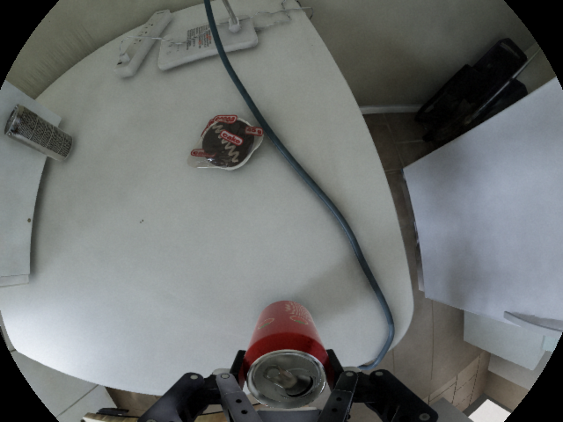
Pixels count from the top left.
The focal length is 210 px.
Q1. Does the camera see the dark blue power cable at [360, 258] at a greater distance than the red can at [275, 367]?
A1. Yes

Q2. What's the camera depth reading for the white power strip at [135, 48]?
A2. 10.0 inches

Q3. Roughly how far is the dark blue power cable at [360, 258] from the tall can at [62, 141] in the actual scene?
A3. 21.0 inches

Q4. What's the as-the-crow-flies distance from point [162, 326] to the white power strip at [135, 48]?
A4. 19.3 inches

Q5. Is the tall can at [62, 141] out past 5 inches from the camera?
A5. Yes

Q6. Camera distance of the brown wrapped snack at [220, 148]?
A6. 8.9 inches

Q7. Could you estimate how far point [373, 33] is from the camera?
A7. 20.2 inches

